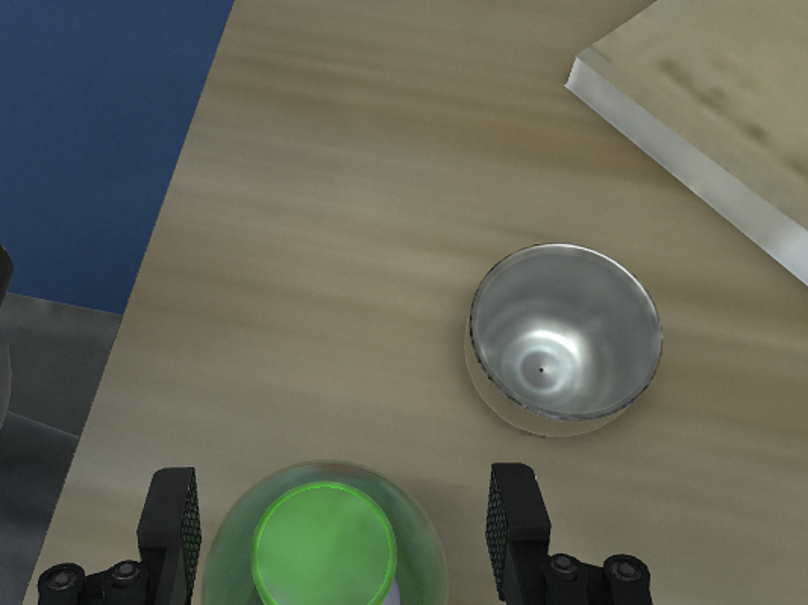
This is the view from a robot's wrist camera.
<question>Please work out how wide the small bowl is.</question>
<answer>8.2 centimetres</answer>
